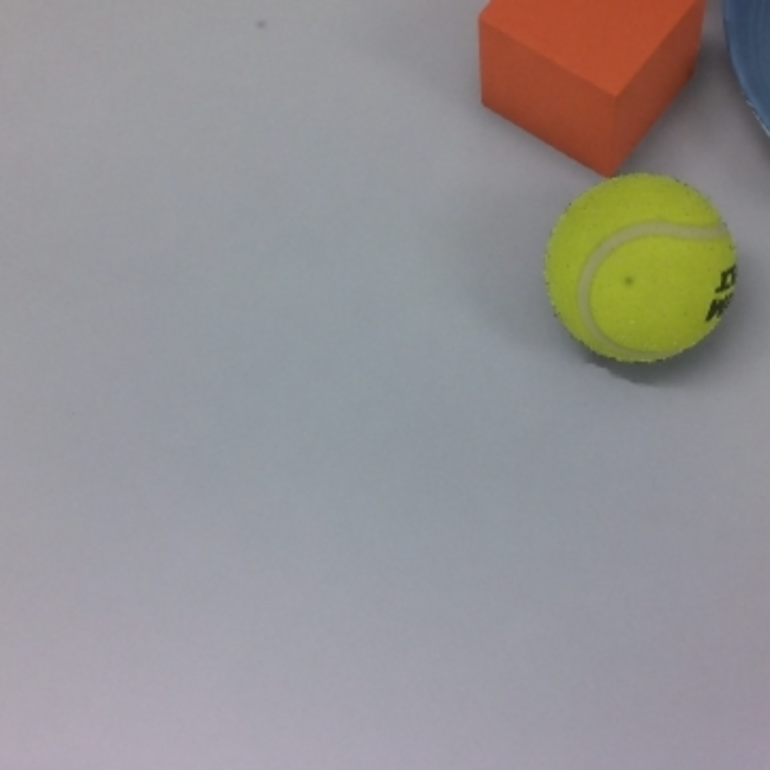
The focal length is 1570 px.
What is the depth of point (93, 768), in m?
0.55
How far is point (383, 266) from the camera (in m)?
0.61
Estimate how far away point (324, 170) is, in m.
0.63
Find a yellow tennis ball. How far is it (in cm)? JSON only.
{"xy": [621, 253], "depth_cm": 53.0}
